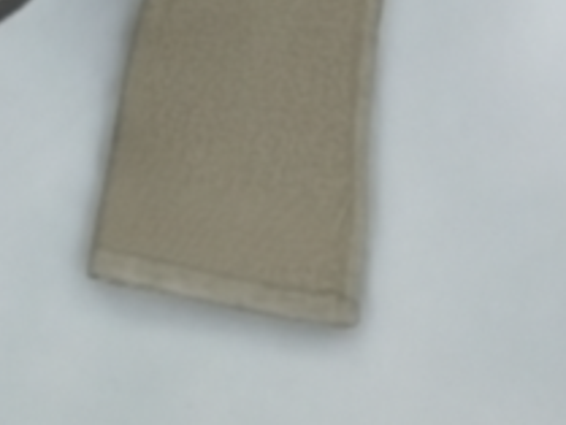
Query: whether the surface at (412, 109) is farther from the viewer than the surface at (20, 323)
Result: Yep.
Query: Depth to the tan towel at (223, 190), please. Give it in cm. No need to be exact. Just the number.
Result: 38
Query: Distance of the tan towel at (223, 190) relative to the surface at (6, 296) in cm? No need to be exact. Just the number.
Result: 15
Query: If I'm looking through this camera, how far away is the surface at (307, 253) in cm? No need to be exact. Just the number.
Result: 38
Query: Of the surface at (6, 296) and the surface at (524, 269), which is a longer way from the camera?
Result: surface at (524, 269)
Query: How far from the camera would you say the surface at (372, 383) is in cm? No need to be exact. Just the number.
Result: 39
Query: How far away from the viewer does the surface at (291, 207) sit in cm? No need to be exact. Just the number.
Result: 39
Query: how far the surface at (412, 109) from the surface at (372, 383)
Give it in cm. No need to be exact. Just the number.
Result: 18
